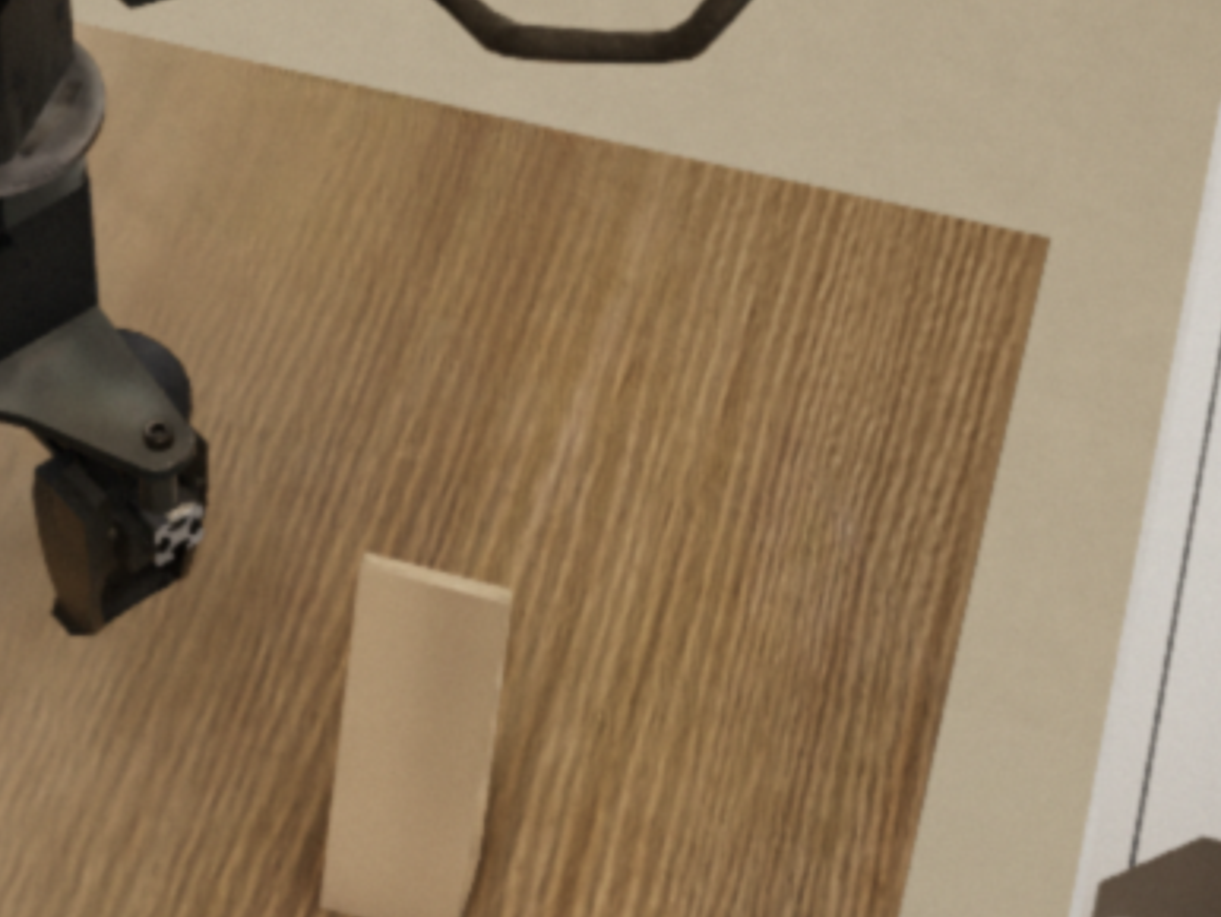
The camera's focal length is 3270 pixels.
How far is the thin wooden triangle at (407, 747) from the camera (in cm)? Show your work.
Actual span ≈ 2.9 cm
Edges: (339, 739), (492, 758)
Span in pixels = √((492 - 339)² + (758 - 739)²) = 154 px
Depth = focal length · actual span / span in pixels = 3270 · 2.9 / 154 = 61.6 cm
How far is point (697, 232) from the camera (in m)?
0.753
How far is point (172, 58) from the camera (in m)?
0.786
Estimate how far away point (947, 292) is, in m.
0.743
